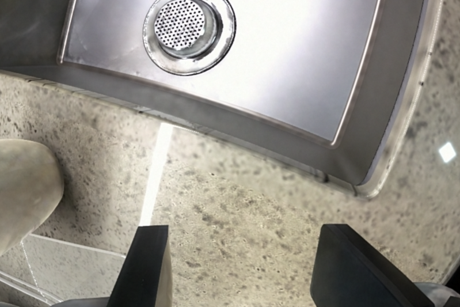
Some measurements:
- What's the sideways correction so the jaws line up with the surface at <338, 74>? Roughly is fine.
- Right by 14 cm.
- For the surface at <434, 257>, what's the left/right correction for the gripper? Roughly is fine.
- Right by 15 cm.
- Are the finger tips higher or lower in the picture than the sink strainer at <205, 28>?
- Lower.
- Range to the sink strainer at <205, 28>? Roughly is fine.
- About 26 cm.
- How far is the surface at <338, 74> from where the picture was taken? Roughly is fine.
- About 25 cm.
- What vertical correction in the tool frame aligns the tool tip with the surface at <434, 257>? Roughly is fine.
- Down by 4 cm.
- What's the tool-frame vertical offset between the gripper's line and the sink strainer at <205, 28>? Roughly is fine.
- Up by 12 cm.
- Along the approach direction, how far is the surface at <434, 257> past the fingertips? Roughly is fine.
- About 6 cm.
